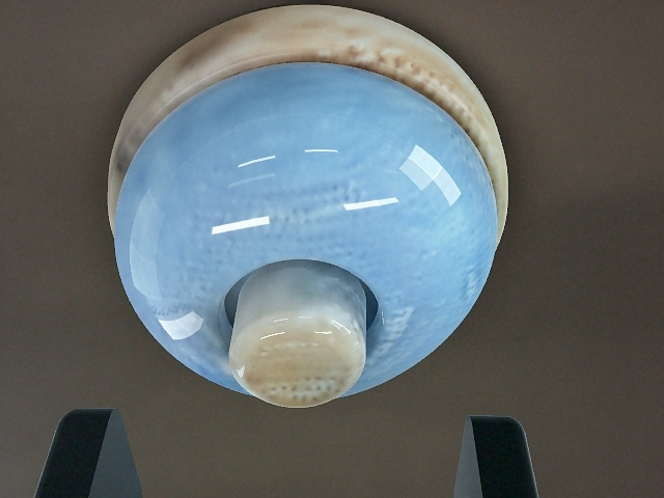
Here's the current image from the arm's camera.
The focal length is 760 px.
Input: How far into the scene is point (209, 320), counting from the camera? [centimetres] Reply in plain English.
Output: Point (209, 320) lies at roughly 10.6 cm from the camera.
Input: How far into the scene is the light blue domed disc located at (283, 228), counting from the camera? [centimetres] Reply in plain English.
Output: The light blue domed disc located at (283, 228) lies at roughly 9.7 cm from the camera.
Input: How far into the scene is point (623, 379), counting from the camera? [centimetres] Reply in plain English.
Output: Point (623, 379) lies at roughly 16.6 cm from the camera.
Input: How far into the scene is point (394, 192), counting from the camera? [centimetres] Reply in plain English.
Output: Point (394, 192) lies at roughly 9.9 cm from the camera.
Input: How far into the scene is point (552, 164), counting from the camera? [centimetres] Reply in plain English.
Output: Point (552, 164) lies at roughly 13.1 cm from the camera.
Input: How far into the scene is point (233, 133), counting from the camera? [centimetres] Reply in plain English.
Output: Point (233, 133) lies at roughly 9.8 cm from the camera.
